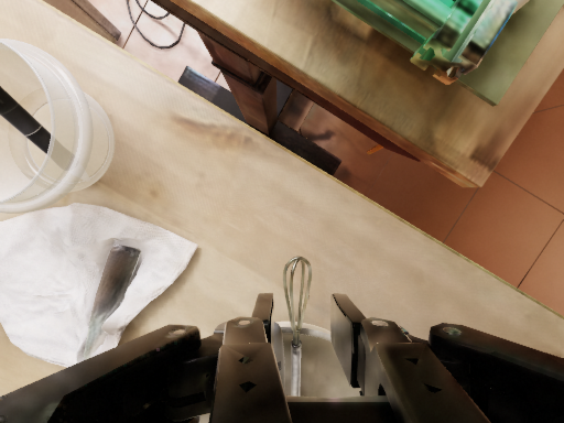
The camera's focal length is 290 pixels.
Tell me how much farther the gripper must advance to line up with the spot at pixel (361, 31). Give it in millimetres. 112mm or so.
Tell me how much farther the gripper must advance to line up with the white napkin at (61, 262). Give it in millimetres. 85mm or so.
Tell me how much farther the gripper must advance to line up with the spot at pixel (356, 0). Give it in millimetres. 90mm or so.
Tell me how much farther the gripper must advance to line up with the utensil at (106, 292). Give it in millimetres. 78mm or so.
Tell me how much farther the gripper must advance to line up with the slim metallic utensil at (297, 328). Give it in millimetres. 31mm or so.
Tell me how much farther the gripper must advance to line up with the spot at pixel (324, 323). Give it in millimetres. 93mm or so.
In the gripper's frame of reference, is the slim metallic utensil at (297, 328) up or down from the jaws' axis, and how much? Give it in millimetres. You'd move 17mm down.
